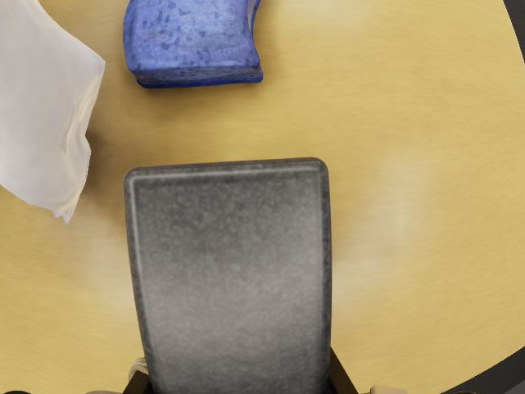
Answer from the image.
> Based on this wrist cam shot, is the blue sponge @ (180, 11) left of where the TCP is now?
yes
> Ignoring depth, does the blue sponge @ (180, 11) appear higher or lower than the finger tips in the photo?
higher
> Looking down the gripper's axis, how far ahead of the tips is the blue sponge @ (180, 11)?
approx. 3.0 centimeters
